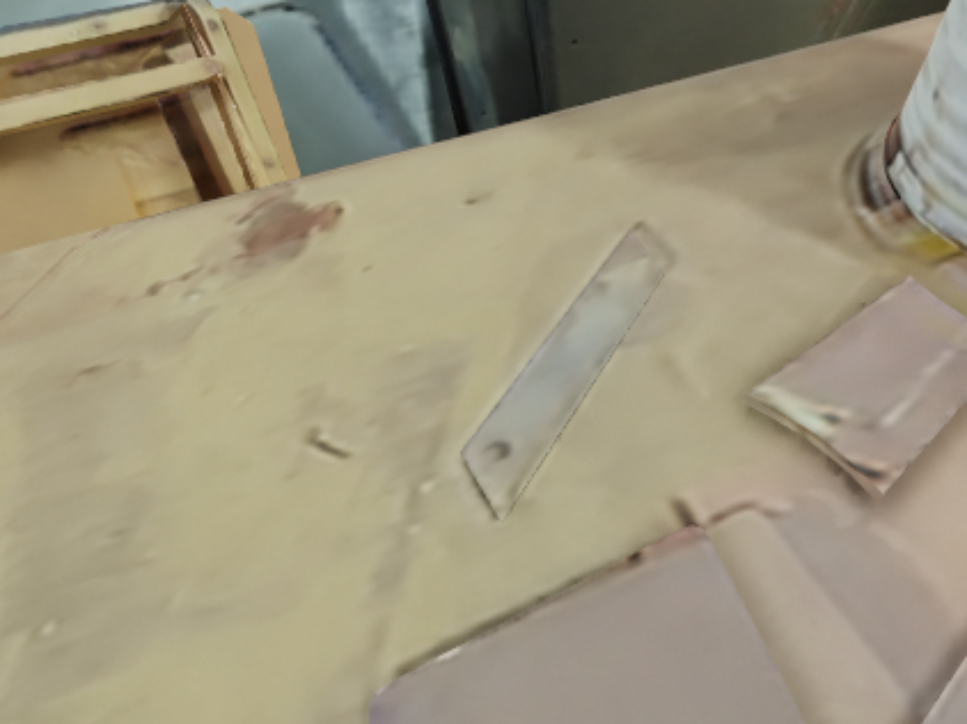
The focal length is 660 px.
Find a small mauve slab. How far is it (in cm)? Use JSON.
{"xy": [892, 402], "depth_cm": 16.6}
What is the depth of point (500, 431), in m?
0.180
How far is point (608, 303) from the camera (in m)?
0.205
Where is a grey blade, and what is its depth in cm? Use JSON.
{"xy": [509, 436], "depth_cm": 17.9}
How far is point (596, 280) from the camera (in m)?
0.211
